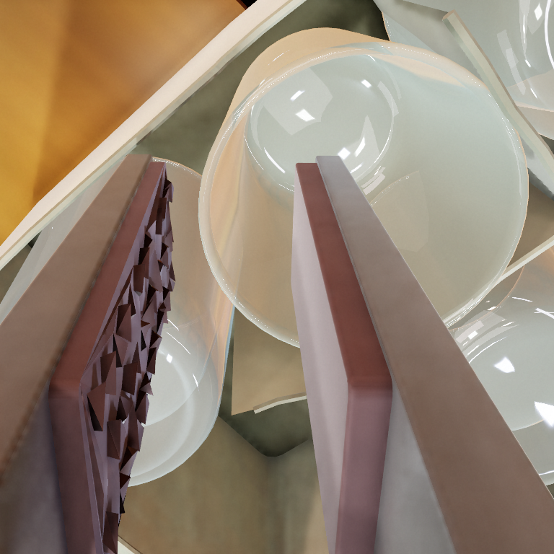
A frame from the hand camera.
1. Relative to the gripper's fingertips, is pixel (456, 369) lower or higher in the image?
Lower.
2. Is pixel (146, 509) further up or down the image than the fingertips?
Down.
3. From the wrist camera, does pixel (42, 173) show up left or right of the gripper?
Left.
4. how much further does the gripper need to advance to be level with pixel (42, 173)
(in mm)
70 mm.
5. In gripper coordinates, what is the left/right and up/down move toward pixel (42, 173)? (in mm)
49 mm left, 13 mm down.
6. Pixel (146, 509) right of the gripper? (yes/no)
No.
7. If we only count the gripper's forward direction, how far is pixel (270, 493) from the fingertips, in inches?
2.0 in.
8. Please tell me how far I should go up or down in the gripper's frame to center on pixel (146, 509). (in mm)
72 mm down.
